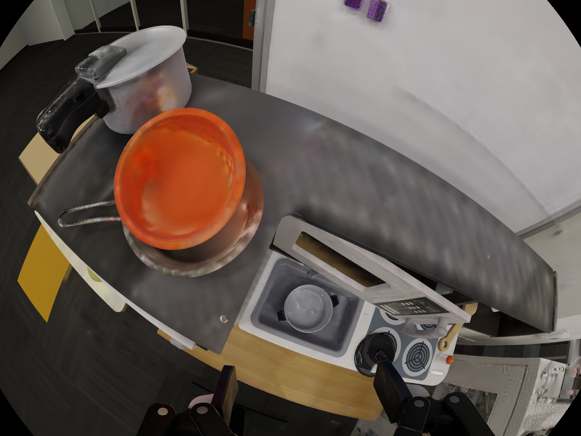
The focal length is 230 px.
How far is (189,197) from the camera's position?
0.199m

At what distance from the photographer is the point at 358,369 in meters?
0.481

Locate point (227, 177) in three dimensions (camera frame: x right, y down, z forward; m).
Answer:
(-0.055, -0.035, 0.195)

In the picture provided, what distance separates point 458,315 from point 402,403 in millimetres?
204

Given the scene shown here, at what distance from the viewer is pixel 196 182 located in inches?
7.90

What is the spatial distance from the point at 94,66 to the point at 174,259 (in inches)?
7.87

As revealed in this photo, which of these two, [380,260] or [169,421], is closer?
[169,421]

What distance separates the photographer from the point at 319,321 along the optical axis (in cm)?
58.3

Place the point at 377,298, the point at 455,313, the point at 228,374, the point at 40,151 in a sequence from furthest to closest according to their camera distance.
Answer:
the point at 40,151, the point at 377,298, the point at 455,313, the point at 228,374

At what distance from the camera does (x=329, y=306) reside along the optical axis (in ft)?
1.866

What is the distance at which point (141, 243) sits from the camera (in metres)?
0.165

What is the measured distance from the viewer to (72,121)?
140mm

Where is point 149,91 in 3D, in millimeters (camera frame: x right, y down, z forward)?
(-143, -128, 181)

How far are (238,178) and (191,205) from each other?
70mm

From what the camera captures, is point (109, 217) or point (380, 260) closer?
point (109, 217)

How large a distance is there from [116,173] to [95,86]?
100mm

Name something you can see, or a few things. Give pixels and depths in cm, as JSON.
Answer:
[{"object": "grey pot", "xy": [308, 307], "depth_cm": 60.0}, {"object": "wooden spoon", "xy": [447, 339], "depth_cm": 32.9}, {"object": "orange bowl", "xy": [193, 200], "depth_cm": 20.0}, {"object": "dark pot lid", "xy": [367, 367], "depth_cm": 47.4}]

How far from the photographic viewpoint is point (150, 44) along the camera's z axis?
15.9 centimetres
